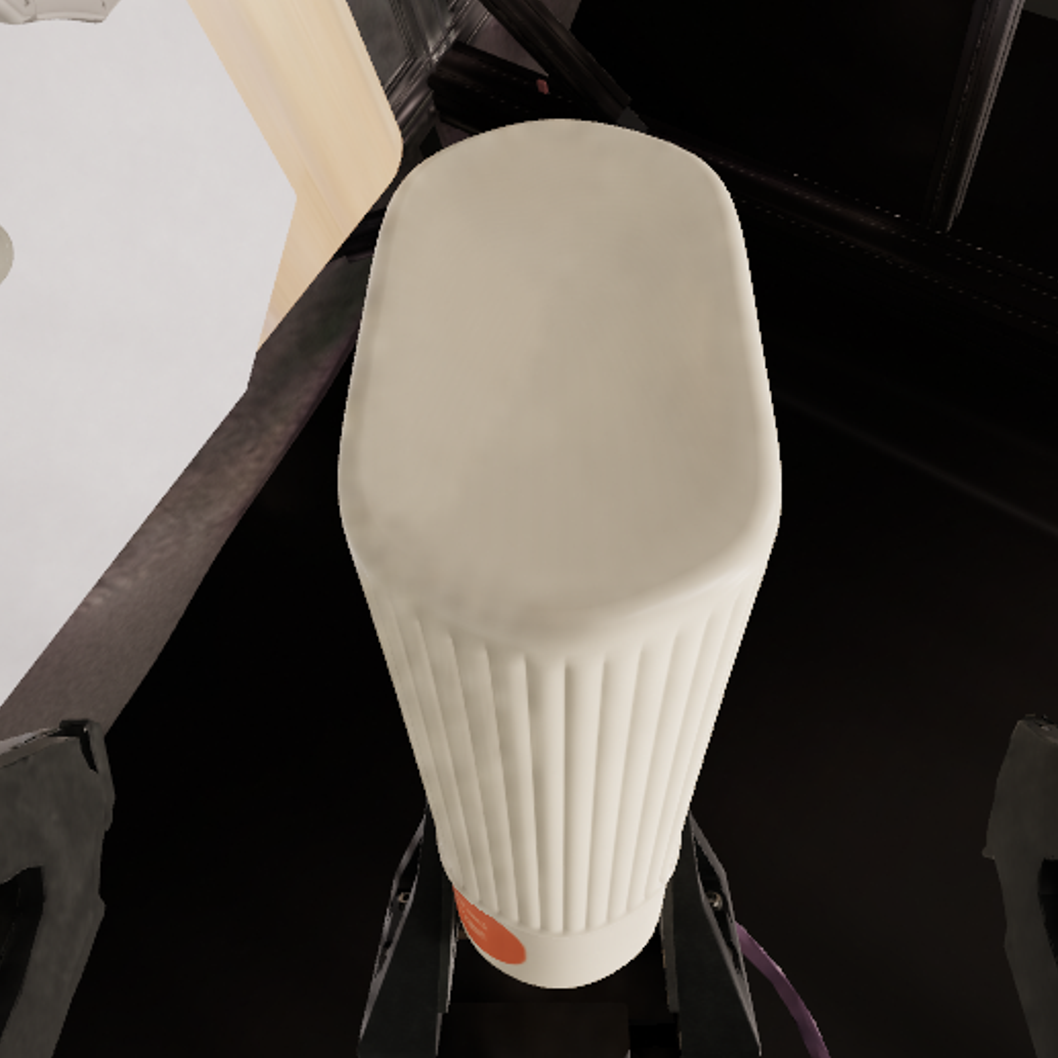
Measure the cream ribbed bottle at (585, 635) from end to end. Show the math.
Physical size: about 16.3 cm
Endpoints: (501, 126), (638, 951)
Size in the image = sqrt((638 - 501)^2 + (951 - 126)^2) = 836 px
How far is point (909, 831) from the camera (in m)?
1.291
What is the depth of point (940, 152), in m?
1.202
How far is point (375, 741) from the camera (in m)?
1.472
